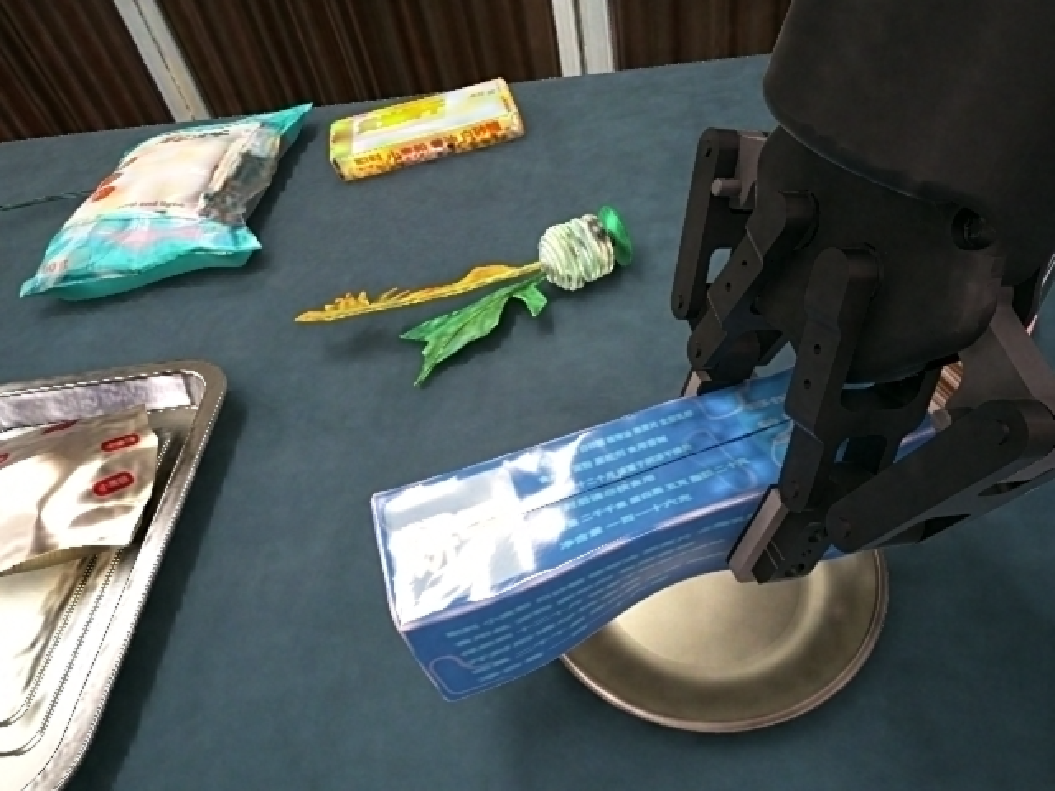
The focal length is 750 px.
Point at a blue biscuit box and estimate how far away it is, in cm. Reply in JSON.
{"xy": [485, 602], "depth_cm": 19.9}
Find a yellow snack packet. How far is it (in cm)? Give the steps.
Location: (403, 131)
Edge pixels: (329, 154), (515, 106)
Apparent span = √((515 − 329)² + (154 − 106)²) = 192 px
Physical span ≈ 14.9 cm
Distance from the camera = focal length × physical span / apparent span = 750 × 14.9 / 192 = 58.2 cm
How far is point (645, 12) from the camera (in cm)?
68.4
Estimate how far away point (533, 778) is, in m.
0.26
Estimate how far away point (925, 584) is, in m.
0.29
